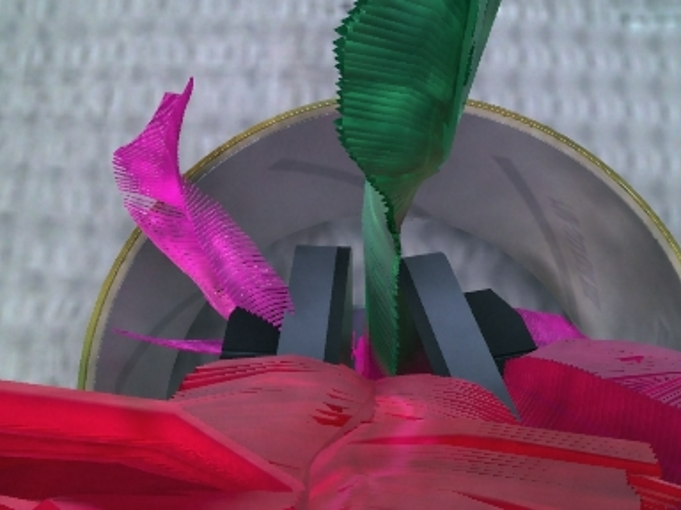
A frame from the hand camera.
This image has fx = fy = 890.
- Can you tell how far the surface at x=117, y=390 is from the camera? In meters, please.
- 0.134 m
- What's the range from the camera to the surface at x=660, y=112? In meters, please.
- 0.191 m
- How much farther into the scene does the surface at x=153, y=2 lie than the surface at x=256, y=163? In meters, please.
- 0.059 m
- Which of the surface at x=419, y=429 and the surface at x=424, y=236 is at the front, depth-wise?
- the surface at x=419, y=429
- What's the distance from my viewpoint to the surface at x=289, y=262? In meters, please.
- 0.181 m
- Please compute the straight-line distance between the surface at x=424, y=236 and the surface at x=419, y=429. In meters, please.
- 0.141 m
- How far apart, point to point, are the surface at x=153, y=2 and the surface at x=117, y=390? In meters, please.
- 0.099 m
